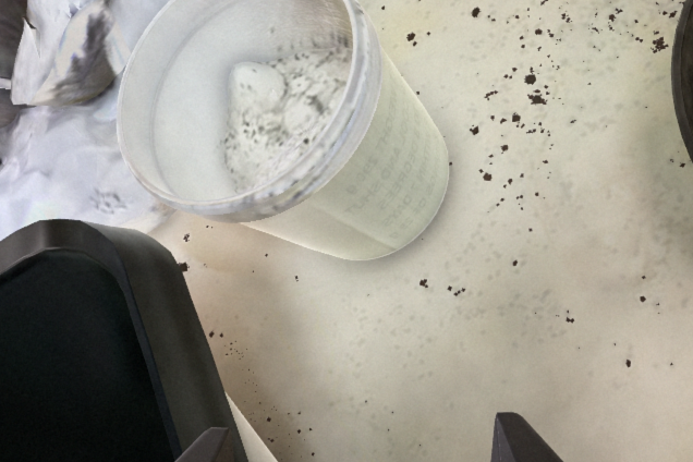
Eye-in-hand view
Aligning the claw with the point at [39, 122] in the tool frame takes 14.8 cm left and 5.4 cm down.
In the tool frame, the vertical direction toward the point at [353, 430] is down.
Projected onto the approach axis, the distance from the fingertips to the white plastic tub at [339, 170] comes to 15.0 cm.
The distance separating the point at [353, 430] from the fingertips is 21.8 cm.
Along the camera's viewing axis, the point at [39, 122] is 36.2 cm out.
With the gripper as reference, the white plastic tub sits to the left.
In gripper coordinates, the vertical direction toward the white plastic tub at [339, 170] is down.
